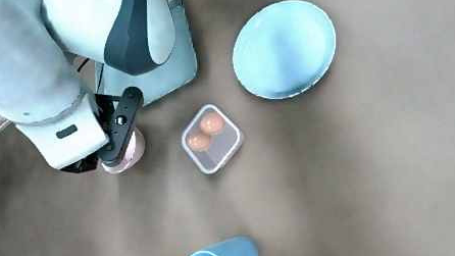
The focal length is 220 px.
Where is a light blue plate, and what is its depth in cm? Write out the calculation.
Location: (302, 47)
Opposite edges: (245, 88), (322, 11)
Size in pixels = √((322 - 245)² + (88 - 11)²) = 109 px
Real size ≈ 18.7 cm
Depth = focal length × real size / size in pixels = 220 × 18.7 / 109 = 37.7 cm
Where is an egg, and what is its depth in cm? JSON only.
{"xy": [196, 143], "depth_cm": 40.0}
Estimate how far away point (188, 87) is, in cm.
50.5
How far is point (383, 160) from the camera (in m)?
0.31
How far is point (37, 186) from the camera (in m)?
0.70
